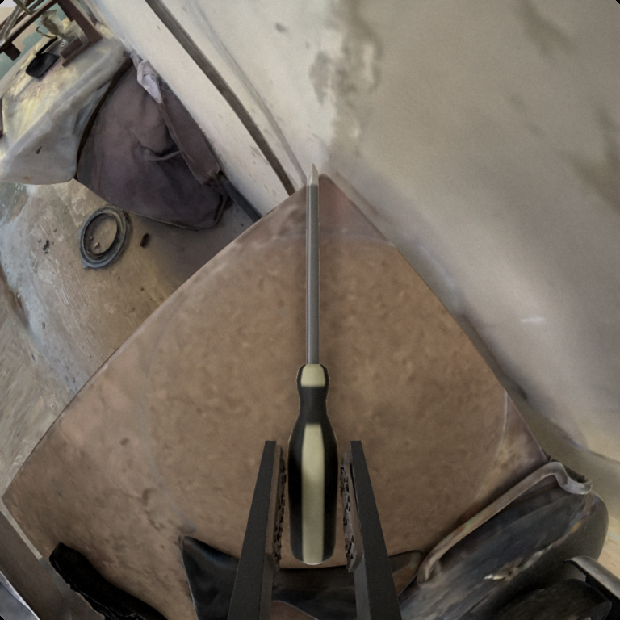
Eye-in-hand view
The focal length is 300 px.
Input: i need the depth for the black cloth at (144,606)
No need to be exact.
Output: roughly 5 in
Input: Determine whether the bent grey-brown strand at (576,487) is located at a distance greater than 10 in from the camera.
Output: no
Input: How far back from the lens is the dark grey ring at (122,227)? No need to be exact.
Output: roughly 36 in
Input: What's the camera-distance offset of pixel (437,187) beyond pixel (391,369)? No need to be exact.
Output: roughly 1 in
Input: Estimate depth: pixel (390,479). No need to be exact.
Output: roughly 5 in
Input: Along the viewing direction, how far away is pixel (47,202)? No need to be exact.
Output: roughly 37 in
